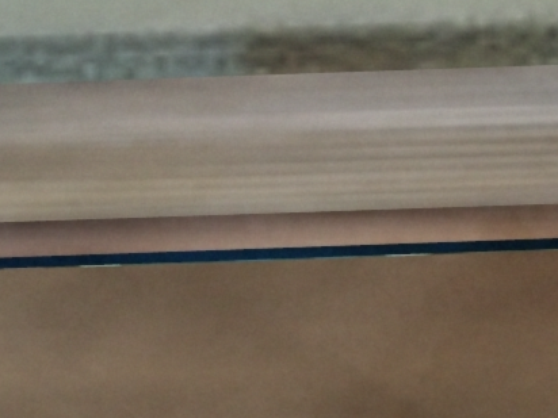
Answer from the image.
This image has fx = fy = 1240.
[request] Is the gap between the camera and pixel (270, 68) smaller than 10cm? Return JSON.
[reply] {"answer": true}
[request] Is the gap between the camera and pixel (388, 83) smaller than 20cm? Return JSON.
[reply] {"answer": true}
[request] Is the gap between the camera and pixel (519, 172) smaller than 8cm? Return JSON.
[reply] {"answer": false}
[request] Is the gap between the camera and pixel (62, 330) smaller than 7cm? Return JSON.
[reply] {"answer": false}
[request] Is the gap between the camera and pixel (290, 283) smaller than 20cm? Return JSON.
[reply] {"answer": true}
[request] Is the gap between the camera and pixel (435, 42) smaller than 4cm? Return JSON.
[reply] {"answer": false}
